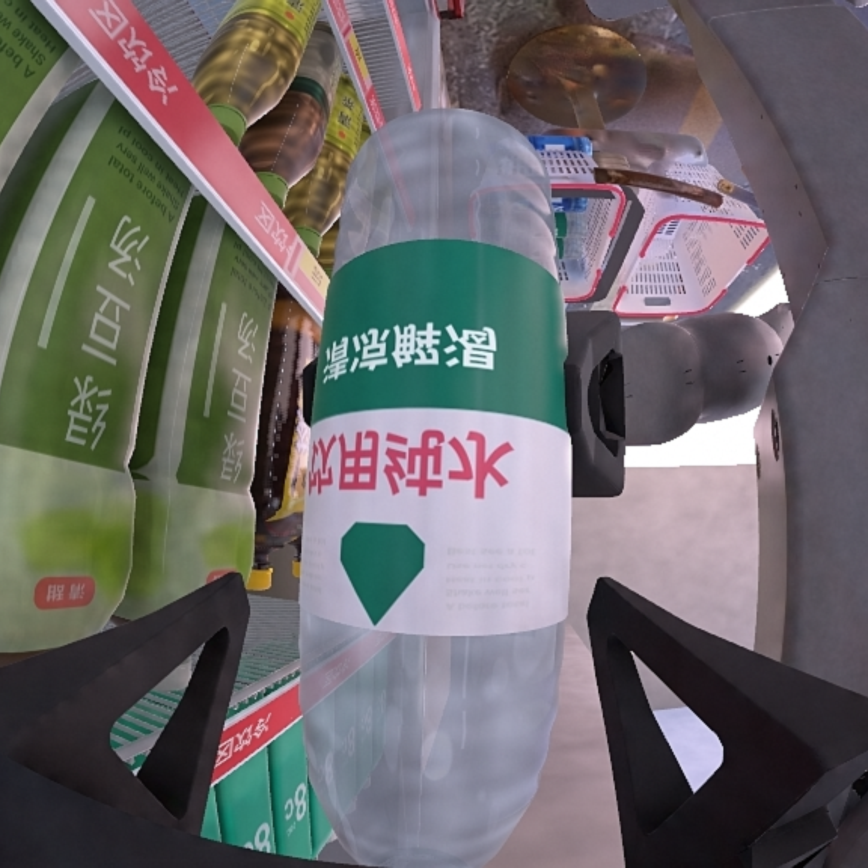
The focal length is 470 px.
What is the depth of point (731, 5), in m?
0.239
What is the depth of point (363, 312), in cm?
9.3
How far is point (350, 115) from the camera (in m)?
0.357
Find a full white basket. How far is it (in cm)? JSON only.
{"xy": [577, 291], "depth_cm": 112.9}
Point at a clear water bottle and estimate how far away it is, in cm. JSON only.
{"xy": [436, 281], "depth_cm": 8.9}
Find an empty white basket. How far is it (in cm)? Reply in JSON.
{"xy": [730, 261], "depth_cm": 92.9}
